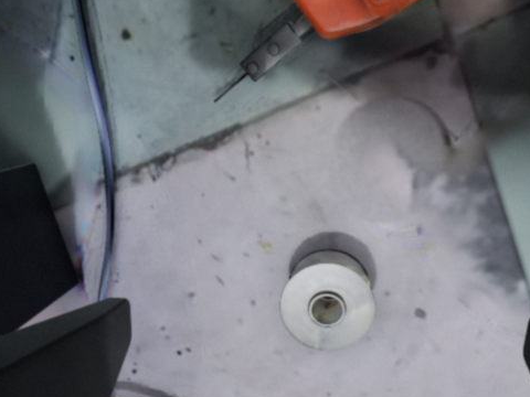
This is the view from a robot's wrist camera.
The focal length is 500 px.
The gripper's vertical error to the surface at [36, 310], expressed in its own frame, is 6.1 centimeters down.
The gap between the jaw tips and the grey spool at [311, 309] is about 14.7 centimeters.
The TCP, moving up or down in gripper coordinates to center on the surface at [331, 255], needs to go 4.0 centimeters down.
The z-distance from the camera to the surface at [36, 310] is 25.6 centimeters.
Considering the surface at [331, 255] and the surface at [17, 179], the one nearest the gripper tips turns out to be the surface at [331, 255].
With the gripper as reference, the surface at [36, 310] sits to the left.
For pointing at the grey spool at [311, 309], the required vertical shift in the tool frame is down.
